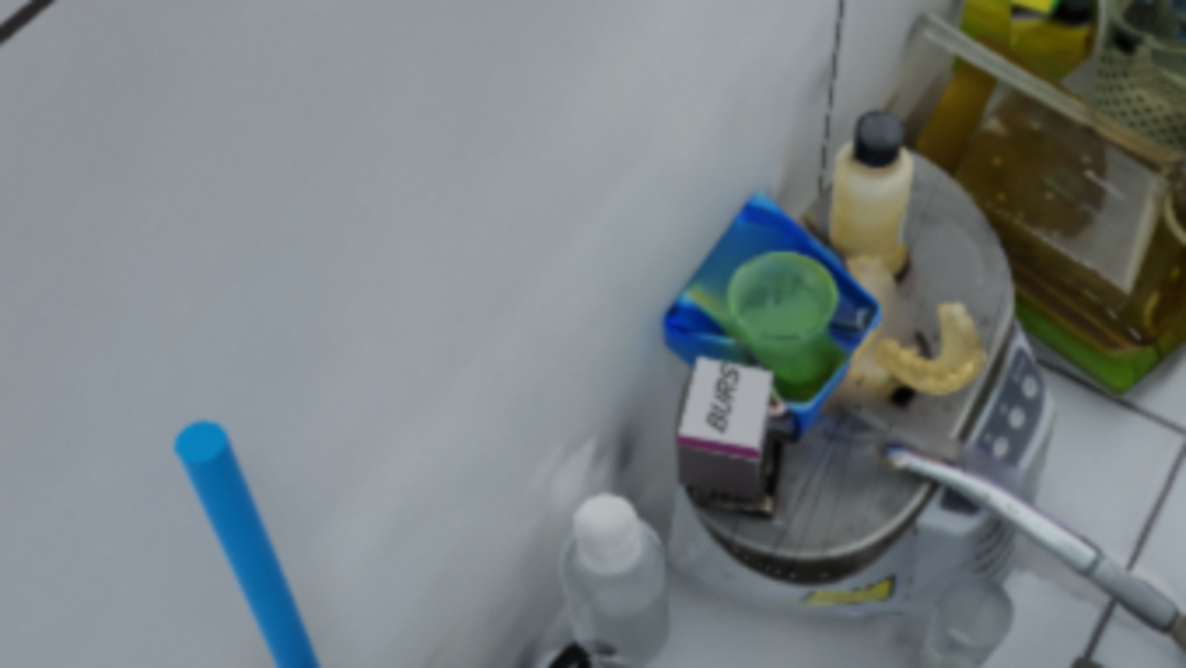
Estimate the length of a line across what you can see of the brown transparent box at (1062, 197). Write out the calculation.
Actual size ≈ 9.0 cm
Endpoints: (969, 143), (1146, 246)
Size in the image = √((1146 − 969)² + (246 − 143)²) = 205 px
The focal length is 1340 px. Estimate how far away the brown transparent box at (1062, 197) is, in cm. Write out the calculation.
Depth = focal length × actual size / size in the image = 1340 × 9.0 / 205 = 58.8 cm
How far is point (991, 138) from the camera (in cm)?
60.7
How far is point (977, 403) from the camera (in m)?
0.511
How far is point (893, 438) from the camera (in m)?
0.487
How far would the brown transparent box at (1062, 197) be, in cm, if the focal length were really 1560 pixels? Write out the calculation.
Depth = focal length × actual size / size in the image = 1560 × 9.0 / 205 = 68.5 cm
